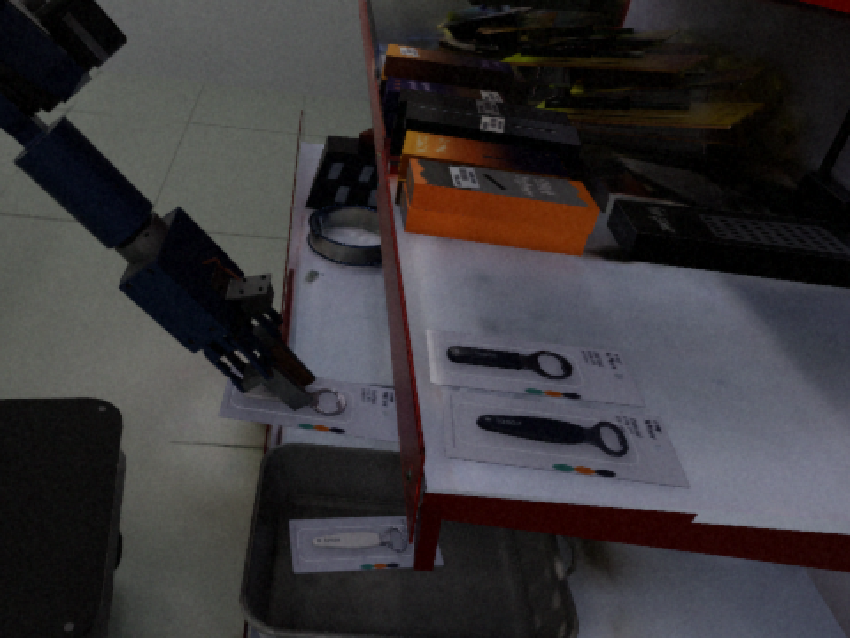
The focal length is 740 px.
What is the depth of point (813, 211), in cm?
85.5
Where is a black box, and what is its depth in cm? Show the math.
Pixel: (537, 135)
Opposite edges: (403, 122), (580, 151)
Apparent size = sqrt((580 - 403)^2 + (151 - 122)^2) = 179 px
Real size ≈ 19.8 cm
Depth = focal length * real size / apparent size = 740 * 19.8 / 179 = 81.9 cm
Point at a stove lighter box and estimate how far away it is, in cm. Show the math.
Pixel: (425, 178)
Opposite edges: (405, 182), (599, 209)
Apparent size = sqrt((599 - 405)^2 + (209 - 182)^2) = 196 px
Real size ≈ 18.8 cm
Depth = focal length * real size / apparent size = 740 * 18.8 / 196 = 71.0 cm
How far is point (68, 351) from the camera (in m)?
2.003
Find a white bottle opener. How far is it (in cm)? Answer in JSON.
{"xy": [356, 536], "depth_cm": 80.0}
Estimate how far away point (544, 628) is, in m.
0.724
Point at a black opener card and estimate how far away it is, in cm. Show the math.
Pixel: (494, 417)
Opposite edges: (443, 423), (676, 452)
Apparent size = sqrt((676 - 443)^2 + (452 - 423)^2) = 235 px
Real size ≈ 16.2 cm
Depth = focal length * real size / apparent size = 740 * 16.2 / 235 = 51.0 cm
